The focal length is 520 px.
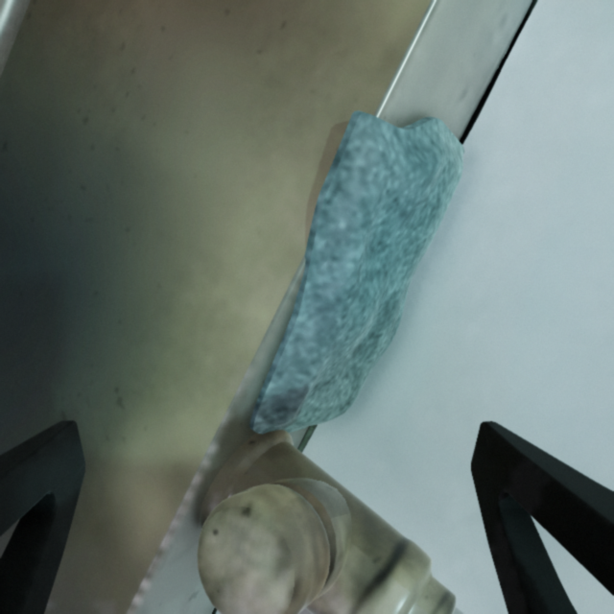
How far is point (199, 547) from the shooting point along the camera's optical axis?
0.160 m

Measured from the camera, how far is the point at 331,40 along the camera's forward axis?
174 millimetres

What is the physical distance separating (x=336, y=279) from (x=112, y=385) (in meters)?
0.099

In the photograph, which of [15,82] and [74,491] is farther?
[15,82]

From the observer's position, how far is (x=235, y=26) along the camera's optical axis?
0.191m

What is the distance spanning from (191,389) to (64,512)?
0.276 ft

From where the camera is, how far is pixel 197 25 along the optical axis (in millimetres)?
198

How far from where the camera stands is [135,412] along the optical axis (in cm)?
19.7

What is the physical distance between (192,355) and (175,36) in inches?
4.88

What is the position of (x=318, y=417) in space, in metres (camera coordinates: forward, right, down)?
(0.218, 0.005, 0.047)

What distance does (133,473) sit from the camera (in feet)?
0.642

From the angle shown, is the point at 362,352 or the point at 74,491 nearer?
the point at 74,491

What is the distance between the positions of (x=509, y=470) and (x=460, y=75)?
0.514 ft

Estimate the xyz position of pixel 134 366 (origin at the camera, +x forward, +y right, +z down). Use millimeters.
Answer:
(199, -66, 23)

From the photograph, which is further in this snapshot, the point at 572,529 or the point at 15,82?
the point at 15,82

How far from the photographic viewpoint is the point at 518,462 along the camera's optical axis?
96mm

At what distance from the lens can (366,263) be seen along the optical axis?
18.4 centimetres
